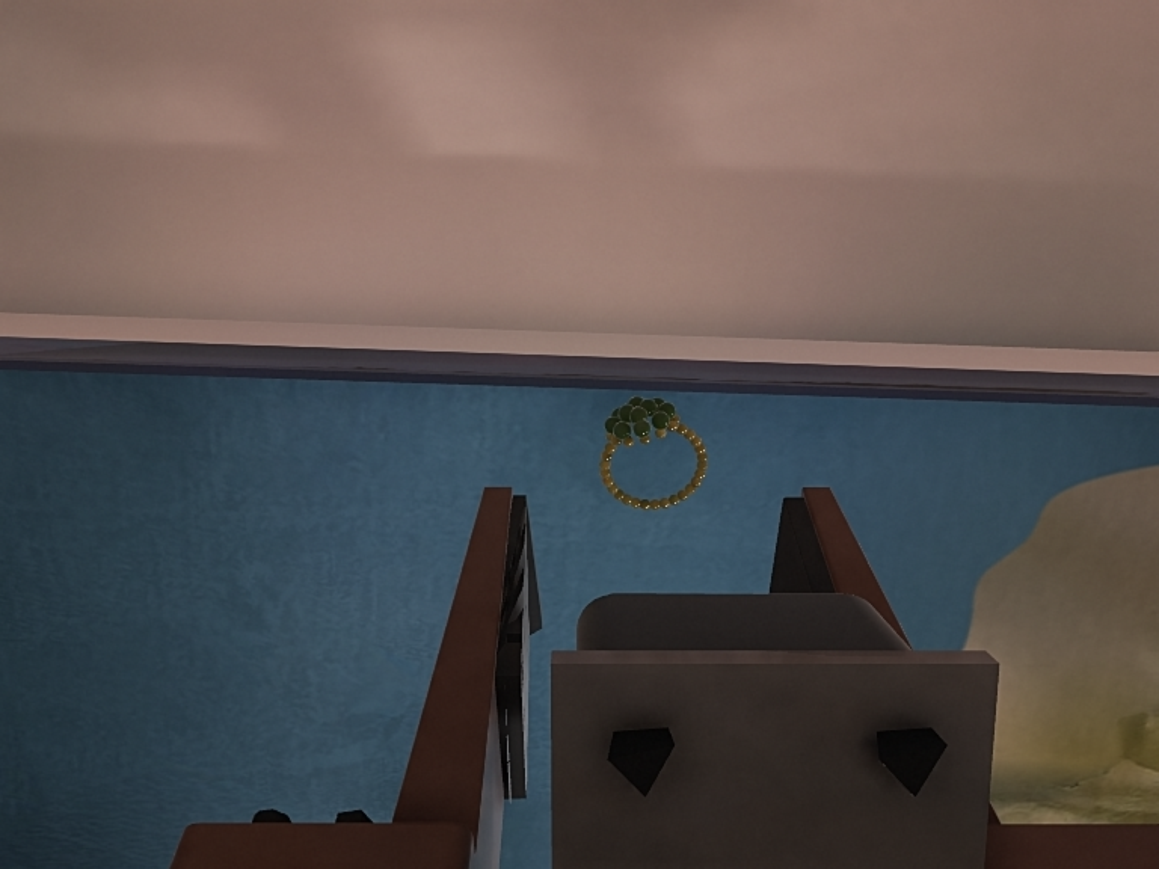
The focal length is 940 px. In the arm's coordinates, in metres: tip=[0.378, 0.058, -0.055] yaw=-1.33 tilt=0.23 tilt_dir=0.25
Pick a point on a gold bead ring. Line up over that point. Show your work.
Gold bead ring: at (666, 415)
Spot straight below the gripper: (638, 459)
Offset right in the picture ≈ 0.004 m
Offset up in the picture ≈ 0.012 m
Picture right, in the arm's axes = (cos(yaw), sin(yaw)) = (cos(-1.33), sin(-1.33)) = (0.238, -0.971)
Picture up, in the arm's axes = (-sin(yaw), cos(yaw)) = (0.971, 0.238)
Move = offset right * picture right + offset up * picture up = 0.004 * (0.238, -0.971) + 0.012 * (0.971, 0.238) = (0.013, -0.001) m
Goal = tip + move = (0.378, 0.058) + (0.013, -0.001) = (0.391, 0.057) m
Length of the move = sqrt(0.013^2 + (-0.001)^2) = 0.013 m
Already lined up (within 0.02 m)? 0.013 < 0.02, so yes
